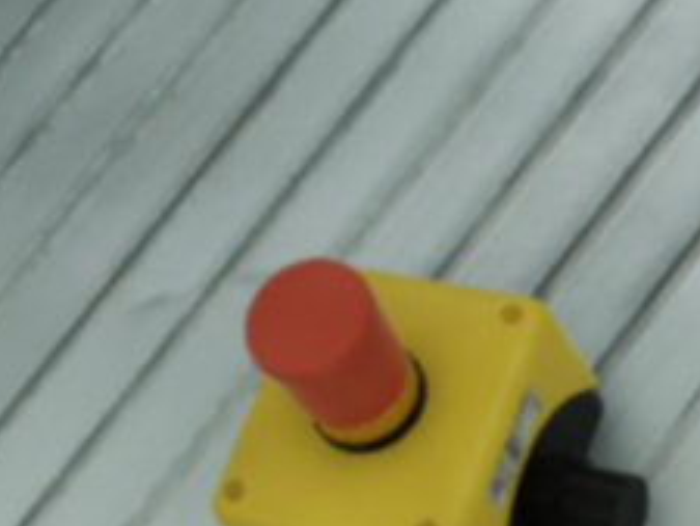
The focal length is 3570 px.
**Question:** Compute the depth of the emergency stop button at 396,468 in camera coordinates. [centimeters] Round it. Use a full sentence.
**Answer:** The camera's distance to the emergency stop button at 396,468 comes out to 90cm.

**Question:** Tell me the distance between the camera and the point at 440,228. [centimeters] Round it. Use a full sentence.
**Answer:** From the look of it, the point at 440,228 is 100cm from the camera.

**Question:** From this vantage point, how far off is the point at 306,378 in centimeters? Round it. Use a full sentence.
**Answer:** The camera is separated from the point at 306,378 by 87cm.

